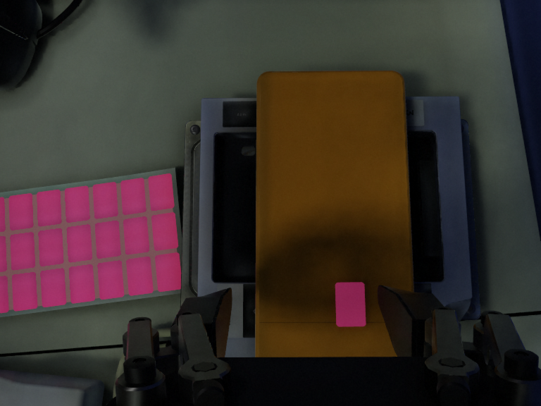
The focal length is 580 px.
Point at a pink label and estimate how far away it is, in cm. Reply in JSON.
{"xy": [353, 294], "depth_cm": 25.0}
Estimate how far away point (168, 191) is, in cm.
30.3
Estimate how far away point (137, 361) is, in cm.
11.8
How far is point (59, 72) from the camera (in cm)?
32.3
